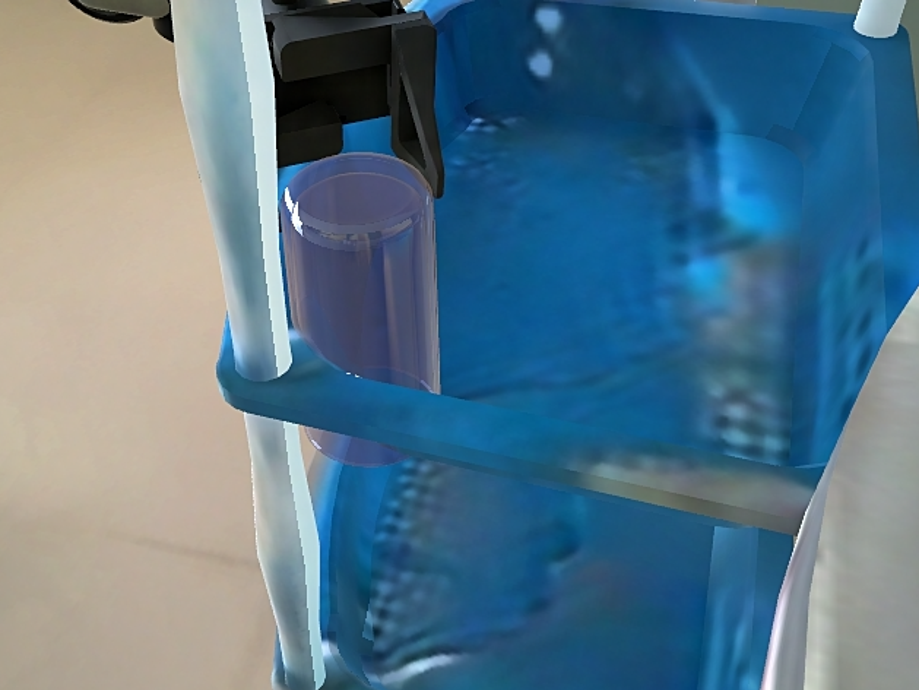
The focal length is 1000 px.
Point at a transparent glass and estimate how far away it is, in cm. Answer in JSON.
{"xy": [339, 287], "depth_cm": 39.9}
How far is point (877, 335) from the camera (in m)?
0.426
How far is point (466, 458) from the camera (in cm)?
39.4
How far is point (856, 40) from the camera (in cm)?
60.8
